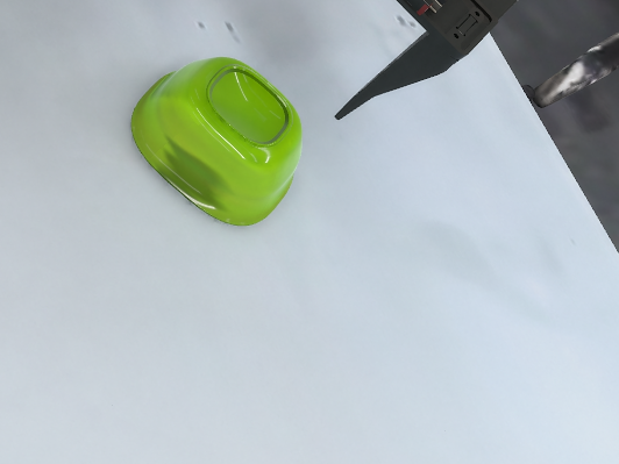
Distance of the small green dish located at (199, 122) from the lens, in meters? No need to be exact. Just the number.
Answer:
1.3
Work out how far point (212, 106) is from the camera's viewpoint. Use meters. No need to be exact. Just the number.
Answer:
1.3
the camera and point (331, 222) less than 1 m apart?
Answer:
No.
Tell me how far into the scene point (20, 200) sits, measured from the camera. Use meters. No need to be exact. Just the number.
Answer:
1.3
